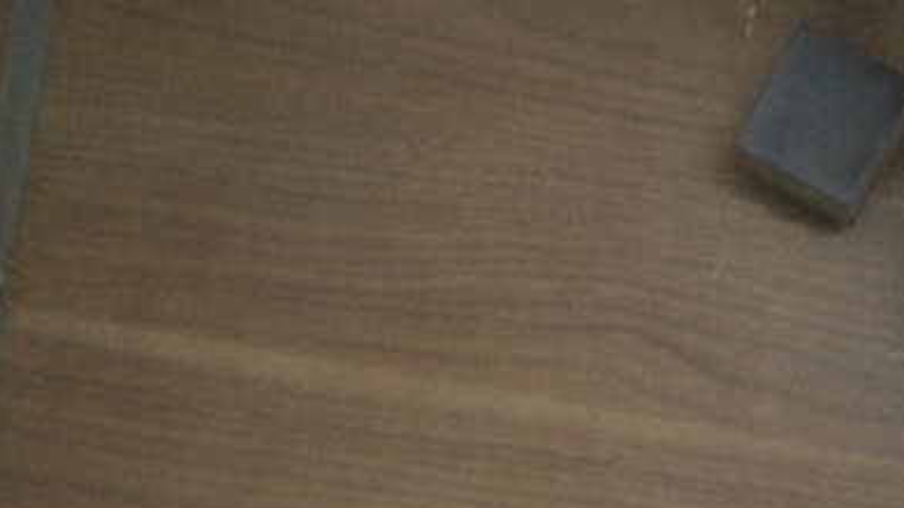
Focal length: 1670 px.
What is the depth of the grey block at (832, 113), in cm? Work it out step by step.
Actual size ≈ 6.6 cm
Edge pixels: (788, 194), (866, 53)
Size in pixels = sqrt((866 - 788)^2 + (194 - 53)^2) = 161 px
Depth = focal length * actual size / size in pixels = 1670 * 6.6 / 161 = 68.5 cm
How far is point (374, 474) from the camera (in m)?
0.71
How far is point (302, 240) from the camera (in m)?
0.72
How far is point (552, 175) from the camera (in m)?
0.71
